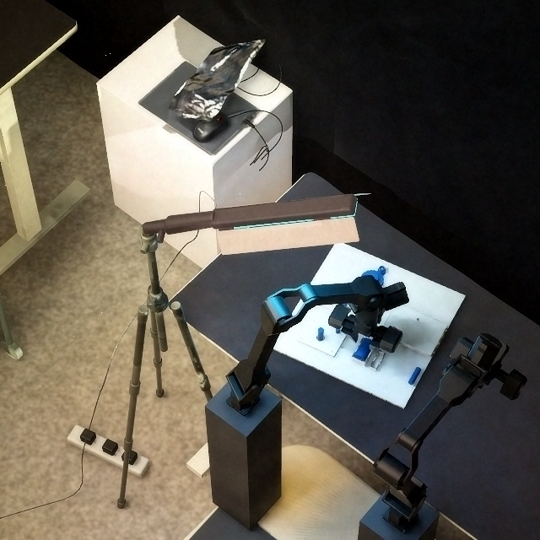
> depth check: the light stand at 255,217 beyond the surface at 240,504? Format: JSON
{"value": false}
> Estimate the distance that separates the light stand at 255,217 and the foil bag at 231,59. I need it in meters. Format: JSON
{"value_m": 1.33}
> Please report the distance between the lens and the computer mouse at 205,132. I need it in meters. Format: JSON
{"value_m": 4.70}
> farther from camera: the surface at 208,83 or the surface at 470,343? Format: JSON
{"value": "surface at 208,83"}
